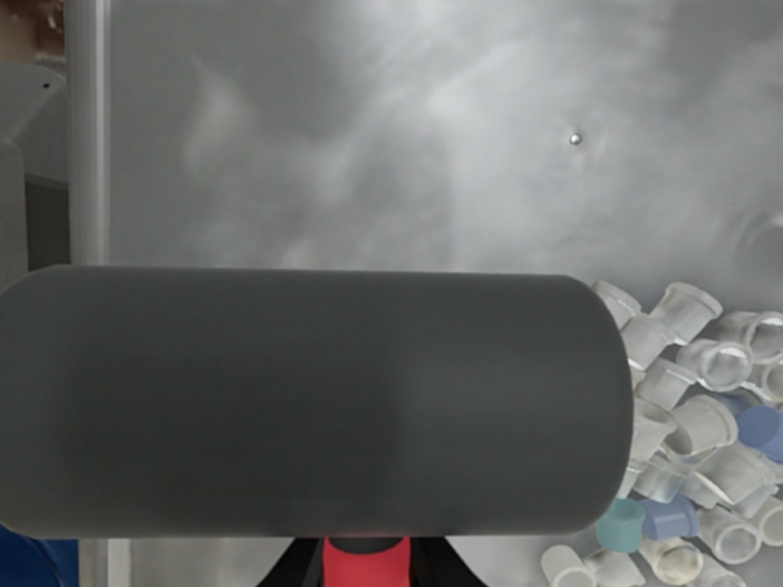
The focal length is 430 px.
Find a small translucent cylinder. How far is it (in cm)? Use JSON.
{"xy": [732, 533], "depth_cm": 19.6}
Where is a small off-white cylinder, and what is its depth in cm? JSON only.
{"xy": [709, 427], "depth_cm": 15.4}
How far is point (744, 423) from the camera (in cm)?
16.6
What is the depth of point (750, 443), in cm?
16.1
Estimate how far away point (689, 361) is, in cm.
17.4
